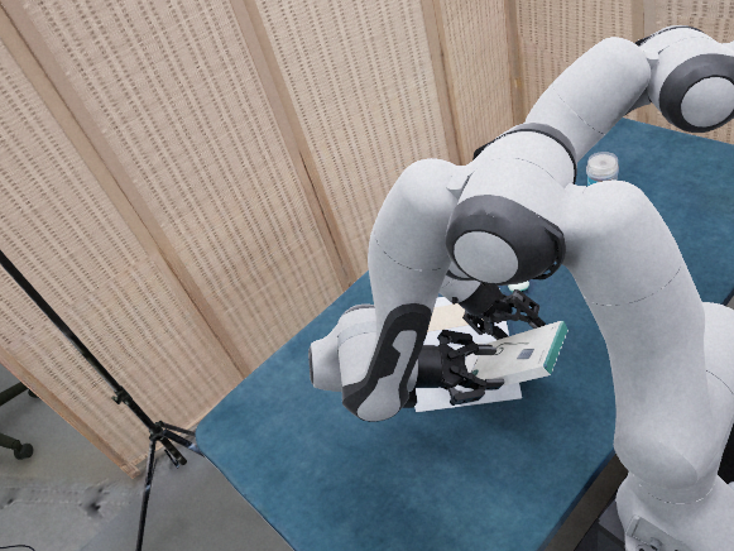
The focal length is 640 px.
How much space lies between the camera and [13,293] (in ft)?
5.369

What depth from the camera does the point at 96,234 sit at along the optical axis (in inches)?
66.58

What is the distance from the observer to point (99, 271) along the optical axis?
1748mm

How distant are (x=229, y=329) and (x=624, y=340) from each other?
1613mm

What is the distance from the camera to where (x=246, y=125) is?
1.783 m

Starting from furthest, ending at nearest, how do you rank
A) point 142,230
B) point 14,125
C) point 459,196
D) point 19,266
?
1. point 142,230
2. point 19,266
3. point 14,125
4. point 459,196

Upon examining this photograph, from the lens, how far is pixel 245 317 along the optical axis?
214.3 cm

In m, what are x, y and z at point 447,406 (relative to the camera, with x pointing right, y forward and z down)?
(0.158, 1.252, 0.256)

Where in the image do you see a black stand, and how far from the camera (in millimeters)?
(157, 426), 1755 millimeters

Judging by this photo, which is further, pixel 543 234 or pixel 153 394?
pixel 153 394

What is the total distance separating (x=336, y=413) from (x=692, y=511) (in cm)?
66.4

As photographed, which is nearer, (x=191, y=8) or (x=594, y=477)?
(x=594, y=477)

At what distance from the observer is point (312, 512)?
3.830ft

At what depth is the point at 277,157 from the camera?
189.3 centimetres

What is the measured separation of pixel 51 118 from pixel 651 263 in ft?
4.497

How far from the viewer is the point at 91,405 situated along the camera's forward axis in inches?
77.13

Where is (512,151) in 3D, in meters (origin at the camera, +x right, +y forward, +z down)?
(0.156, 0.683, -0.133)

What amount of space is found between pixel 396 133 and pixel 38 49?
1.019 meters
